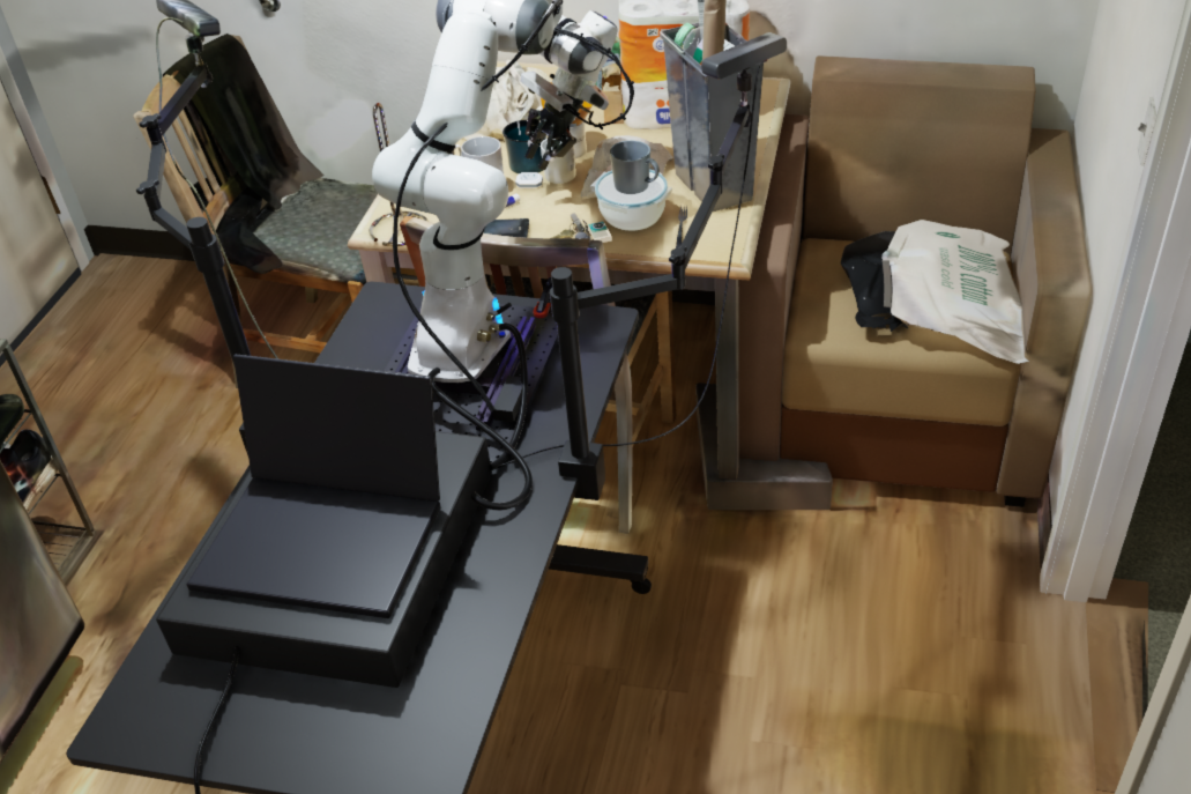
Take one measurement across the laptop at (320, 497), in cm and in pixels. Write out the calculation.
Physical size ≈ 37.7 cm
Edges: (305, 606), (339, 366)
Apparent size = √((339 − 305)² + (606 − 366)²) = 242 px
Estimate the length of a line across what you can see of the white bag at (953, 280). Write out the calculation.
Physical size ≈ 35.5 cm
Edges: (882, 255), (1020, 304)
Apparent size = √((1020 − 882)² + (304 − 255)²) = 146 px
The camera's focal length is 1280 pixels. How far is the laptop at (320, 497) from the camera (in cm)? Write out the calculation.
Distance = focal length × physical size ÷ apparent size = 1280 × 37.7 ÷ 242 = 199.4 cm
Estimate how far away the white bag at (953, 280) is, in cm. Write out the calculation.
Distance = focal length × physical size ÷ apparent size = 1280 × 35.5 ÷ 146 = 311.2 cm
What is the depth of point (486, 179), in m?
2.209
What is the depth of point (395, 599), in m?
1.948
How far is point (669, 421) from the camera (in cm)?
354.0
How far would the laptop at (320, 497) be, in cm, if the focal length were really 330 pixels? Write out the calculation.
Distance = focal length × physical size ÷ apparent size = 330 × 37.7 ÷ 242 = 51.4 cm
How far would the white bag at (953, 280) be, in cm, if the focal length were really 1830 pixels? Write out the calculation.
Distance = focal length × physical size ÷ apparent size = 1830 × 35.5 ÷ 146 = 445.0 cm
